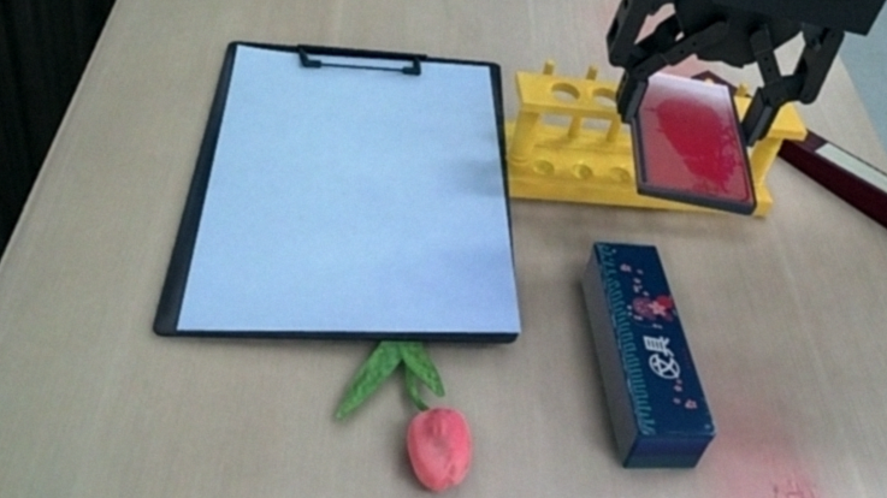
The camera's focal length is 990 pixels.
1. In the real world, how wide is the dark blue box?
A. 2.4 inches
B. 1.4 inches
A
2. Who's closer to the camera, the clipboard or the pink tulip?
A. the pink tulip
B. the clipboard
A
